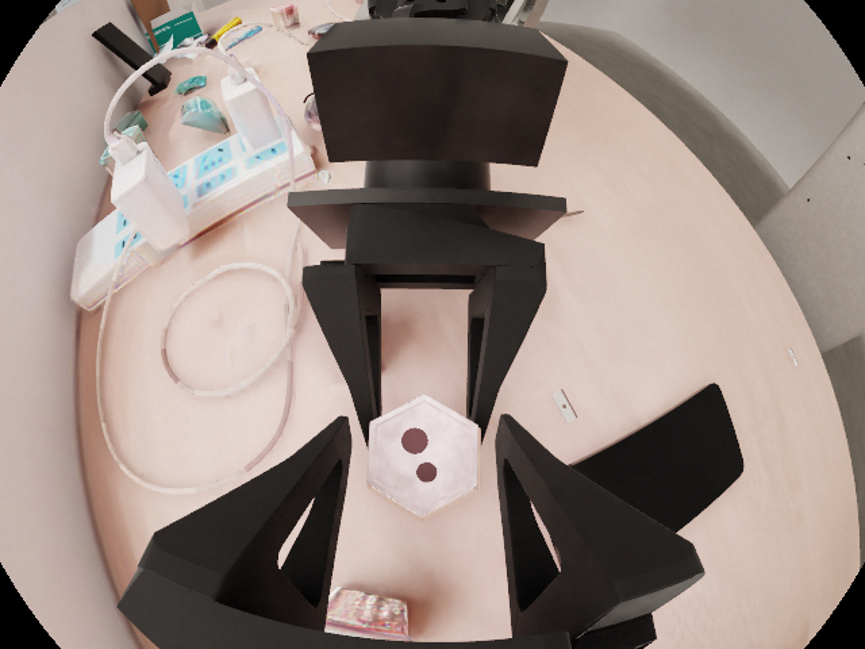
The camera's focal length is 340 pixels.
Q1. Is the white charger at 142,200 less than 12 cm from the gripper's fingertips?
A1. No.

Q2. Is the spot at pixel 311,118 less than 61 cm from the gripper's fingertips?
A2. Yes.

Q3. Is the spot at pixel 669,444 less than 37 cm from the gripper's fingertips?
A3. Yes.

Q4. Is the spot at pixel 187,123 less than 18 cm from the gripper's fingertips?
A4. No.

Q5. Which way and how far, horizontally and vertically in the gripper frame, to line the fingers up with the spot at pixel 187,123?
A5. 22.8 cm left, 14.9 cm up.

